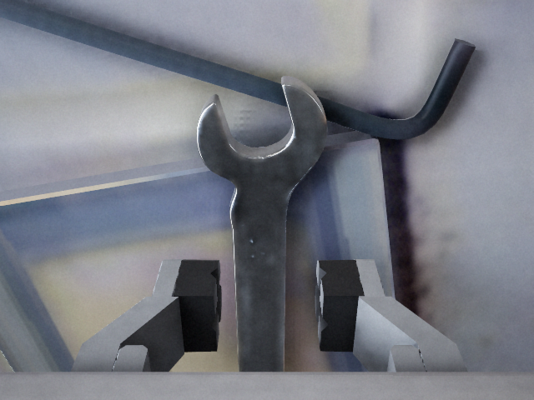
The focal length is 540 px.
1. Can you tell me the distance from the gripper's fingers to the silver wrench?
around 0.7 inches
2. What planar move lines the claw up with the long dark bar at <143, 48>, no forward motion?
left: 1.3 inches and up: 2.2 inches
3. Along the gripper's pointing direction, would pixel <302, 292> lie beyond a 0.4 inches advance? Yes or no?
yes
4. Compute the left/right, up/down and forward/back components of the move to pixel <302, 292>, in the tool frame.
right: 0.4 inches, down: 0.9 inches and forward: 0.9 inches
